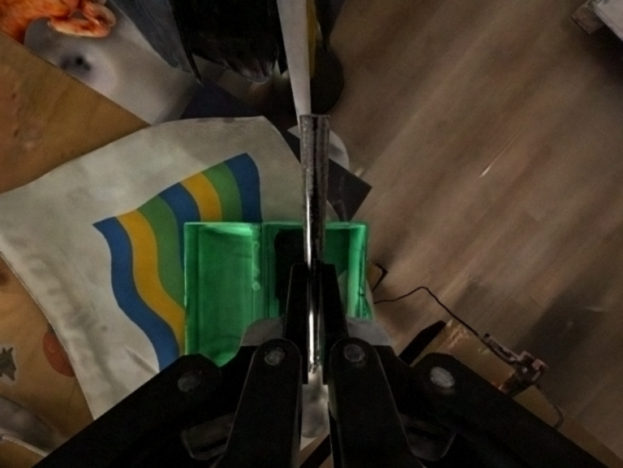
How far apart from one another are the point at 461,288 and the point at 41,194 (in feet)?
4.662

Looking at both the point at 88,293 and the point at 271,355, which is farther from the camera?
the point at 88,293

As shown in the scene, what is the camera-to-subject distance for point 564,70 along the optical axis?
1.144 metres

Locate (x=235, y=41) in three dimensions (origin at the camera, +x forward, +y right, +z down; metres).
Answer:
(0.538, -0.164, -0.418)

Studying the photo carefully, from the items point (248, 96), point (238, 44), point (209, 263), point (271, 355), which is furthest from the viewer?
point (248, 96)

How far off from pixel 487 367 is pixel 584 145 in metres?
1.355

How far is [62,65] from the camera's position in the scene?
0.728 metres

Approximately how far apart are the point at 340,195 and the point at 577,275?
1.325 meters

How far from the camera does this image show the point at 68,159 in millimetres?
238

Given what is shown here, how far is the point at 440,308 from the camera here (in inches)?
47.91

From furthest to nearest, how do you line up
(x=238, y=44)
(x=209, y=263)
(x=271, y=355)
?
(x=238, y=44) > (x=209, y=263) > (x=271, y=355)

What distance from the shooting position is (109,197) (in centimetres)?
23.2

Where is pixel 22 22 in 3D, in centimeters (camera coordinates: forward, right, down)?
(62.1, -72.4, -52.9)

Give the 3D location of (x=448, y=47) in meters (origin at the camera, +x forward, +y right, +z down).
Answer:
(1.137, 0.630, -0.853)

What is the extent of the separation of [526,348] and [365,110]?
4.609 feet

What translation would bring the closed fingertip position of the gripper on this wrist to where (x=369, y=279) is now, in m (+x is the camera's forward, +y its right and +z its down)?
(0.139, 0.056, 0.025)

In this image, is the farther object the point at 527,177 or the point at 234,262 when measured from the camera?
the point at 527,177

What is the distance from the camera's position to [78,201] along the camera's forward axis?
0.229 meters

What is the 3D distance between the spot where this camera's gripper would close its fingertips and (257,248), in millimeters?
79

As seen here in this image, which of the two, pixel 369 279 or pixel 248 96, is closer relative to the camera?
pixel 369 279

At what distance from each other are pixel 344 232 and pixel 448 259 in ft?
3.818

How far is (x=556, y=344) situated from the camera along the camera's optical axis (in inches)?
48.39

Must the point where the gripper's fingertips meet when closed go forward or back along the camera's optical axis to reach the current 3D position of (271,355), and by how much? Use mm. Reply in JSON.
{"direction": "back", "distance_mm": 46}

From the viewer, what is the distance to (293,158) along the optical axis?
0.249 meters

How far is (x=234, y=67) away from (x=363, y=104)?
72.4cm

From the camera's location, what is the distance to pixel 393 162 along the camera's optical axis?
1171mm

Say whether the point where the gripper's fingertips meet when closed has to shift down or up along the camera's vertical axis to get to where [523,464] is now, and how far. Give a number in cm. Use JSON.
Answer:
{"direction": "down", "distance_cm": 1.8}
